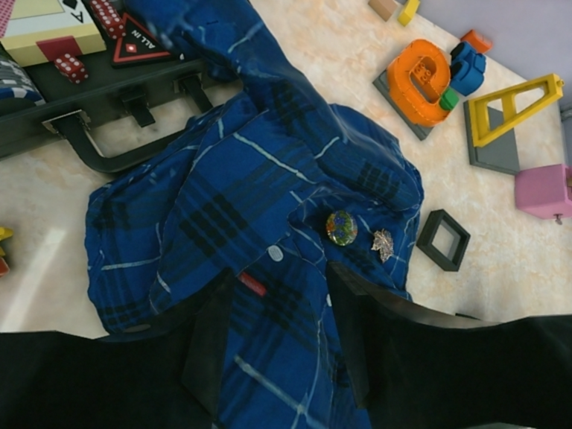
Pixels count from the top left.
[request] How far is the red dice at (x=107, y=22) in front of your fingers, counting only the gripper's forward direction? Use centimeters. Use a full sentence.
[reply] The red dice at (x=107, y=22) lies ahead of the gripper tips, along the gripper axis, by 19.9 cm.
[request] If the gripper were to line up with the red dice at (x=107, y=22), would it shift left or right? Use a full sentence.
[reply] The red dice at (x=107, y=22) lies to the gripper's left.
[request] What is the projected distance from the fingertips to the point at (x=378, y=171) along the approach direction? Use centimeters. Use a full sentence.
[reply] Projected onto the approach axis, the distance from the fingertips to the point at (x=378, y=171) comes to 11.8 cm.
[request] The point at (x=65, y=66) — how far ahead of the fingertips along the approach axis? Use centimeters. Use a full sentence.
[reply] The forward offset of the point at (x=65, y=66) from the gripper's fingertips along the gripper's pointing direction is 15.9 cm.
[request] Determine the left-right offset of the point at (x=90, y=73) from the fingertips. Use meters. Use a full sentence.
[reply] Lining my fingers up with the point at (x=90, y=73) takes a sideways move of 0.169 m to the left.
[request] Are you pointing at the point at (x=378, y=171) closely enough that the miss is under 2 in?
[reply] No
